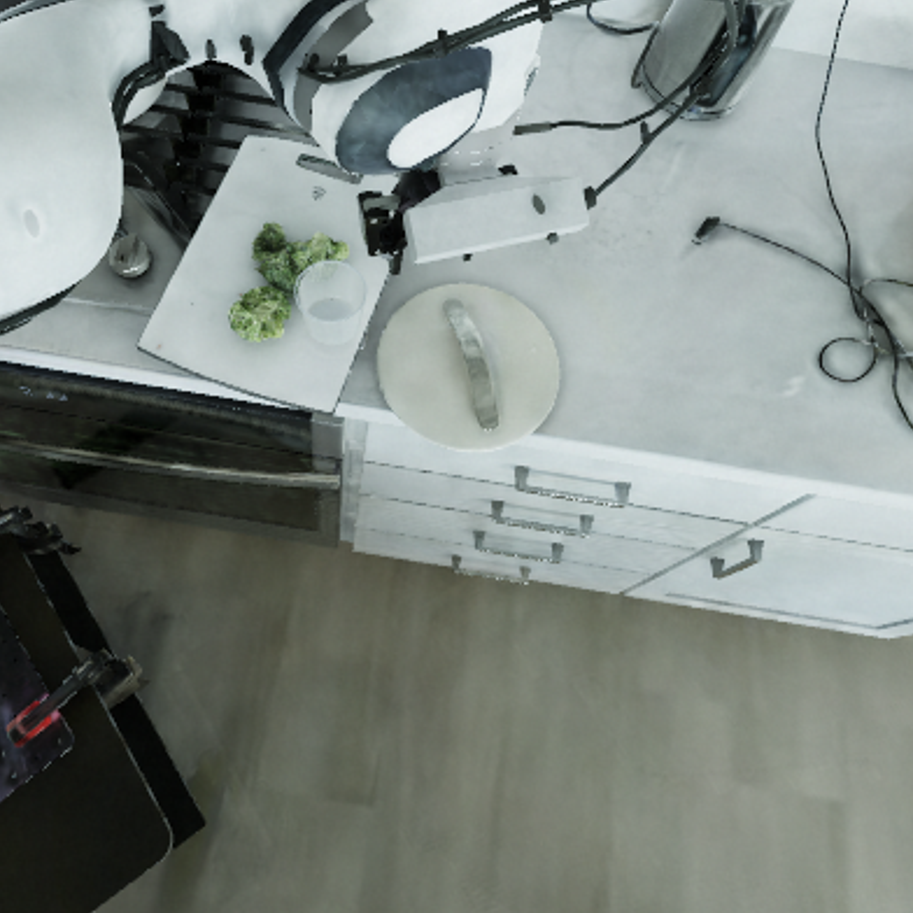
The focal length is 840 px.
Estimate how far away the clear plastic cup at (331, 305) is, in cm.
83.0
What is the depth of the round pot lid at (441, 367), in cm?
92.4
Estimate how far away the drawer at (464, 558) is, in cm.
158.1
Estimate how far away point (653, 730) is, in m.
1.670
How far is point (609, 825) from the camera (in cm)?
159.3
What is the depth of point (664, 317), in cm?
97.3
